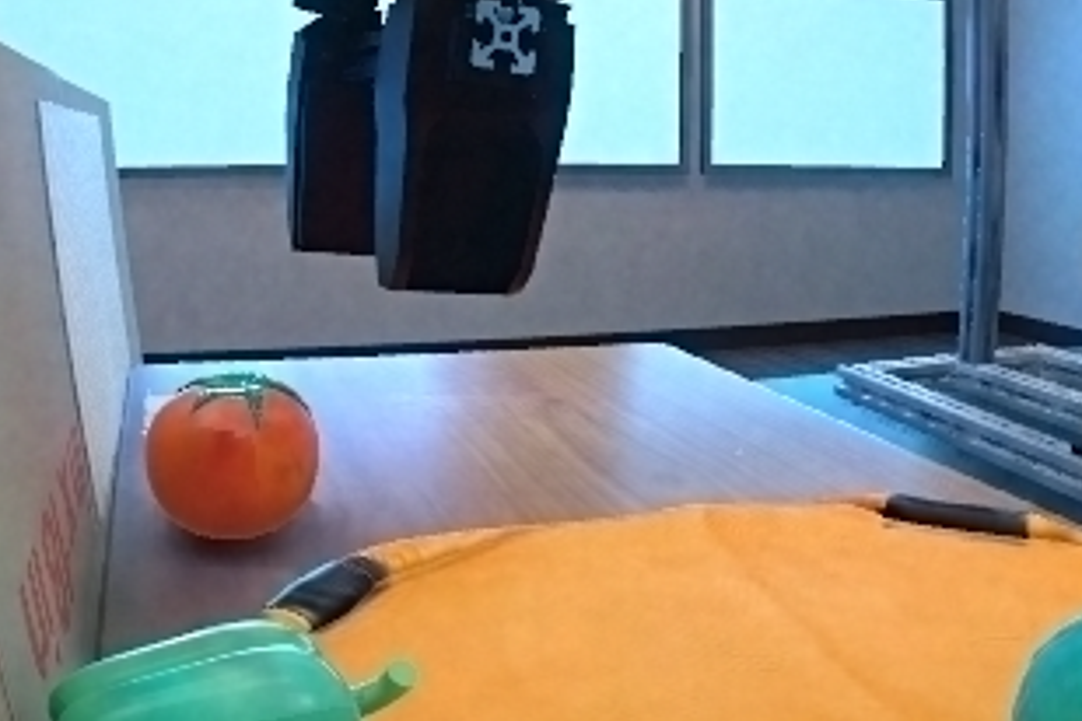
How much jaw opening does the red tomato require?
about 5.8 cm

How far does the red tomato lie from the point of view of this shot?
about 33.0 cm

